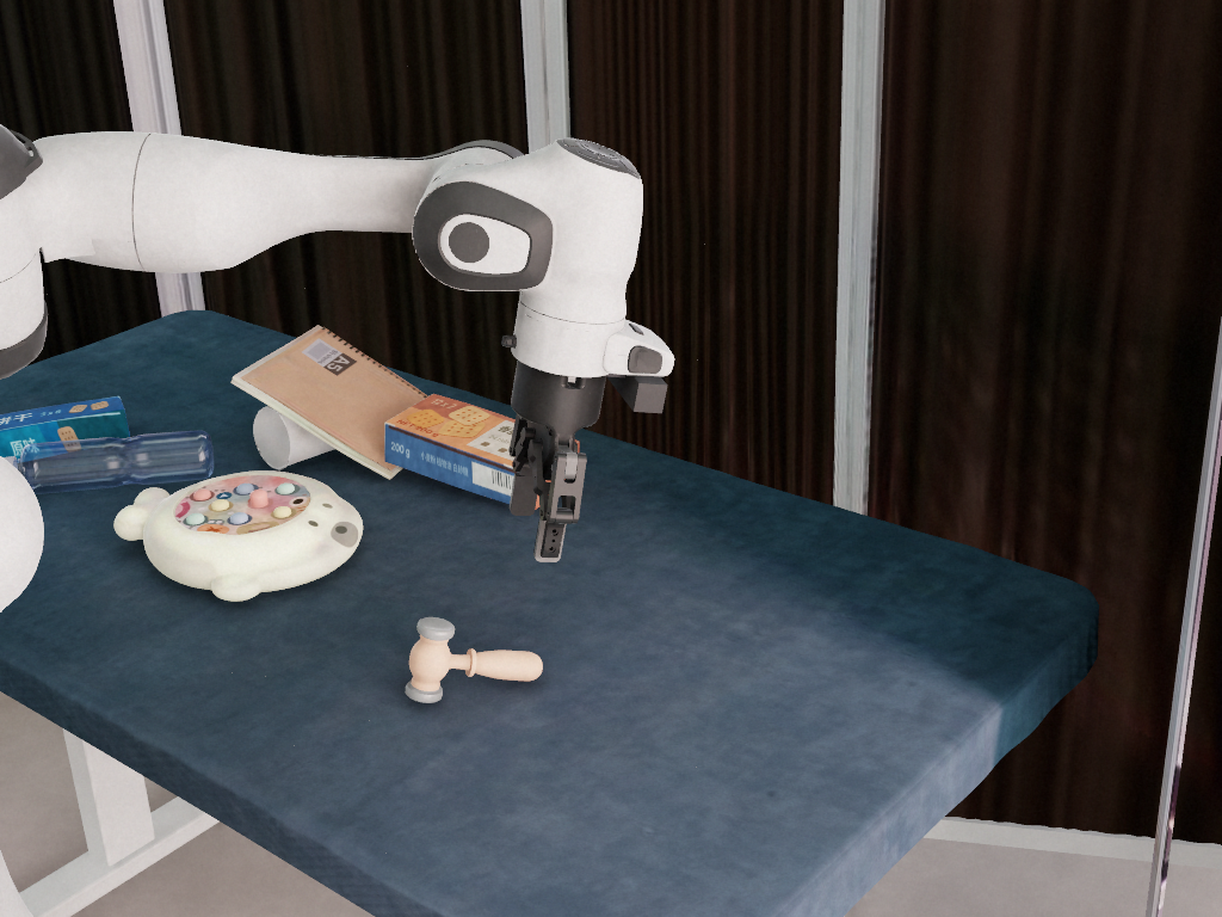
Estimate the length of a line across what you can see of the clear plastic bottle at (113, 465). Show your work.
Physical size ≈ 5.6 cm
Edges: (111, 437), (115, 486)
Size in pixels = sqrt((115 - 111)^2 + (486 - 437)^2) = 49 px
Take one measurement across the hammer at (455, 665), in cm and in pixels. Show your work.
Physical size ≈ 9.8 cm
Edges: (410, 655), (515, 680)
Size in pixels = sqrt((515 - 410)^2 + (680 - 655)^2) = 108 px
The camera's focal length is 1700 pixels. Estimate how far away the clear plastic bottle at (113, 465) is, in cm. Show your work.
Distance = focal length * physical size / size in pixels = 1700 * 5.6 / 49 = 194.3 cm
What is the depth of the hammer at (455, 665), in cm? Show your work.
Distance = focal length * physical size / size in pixels = 1700 * 9.8 / 108 = 154.3 cm
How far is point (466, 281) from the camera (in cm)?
133.0
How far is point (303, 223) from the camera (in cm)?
141.6
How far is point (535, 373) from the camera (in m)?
1.37
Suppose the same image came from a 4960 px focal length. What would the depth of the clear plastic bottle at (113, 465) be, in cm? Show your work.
Distance = focal length * physical size / size in pixels = 4960 * 5.6 / 49 = 566.9 cm
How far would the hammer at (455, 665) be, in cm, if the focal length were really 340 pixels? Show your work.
Distance = focal length * physical size / size in pixels = 340 * 9.8 / 108 = 30.9 cm
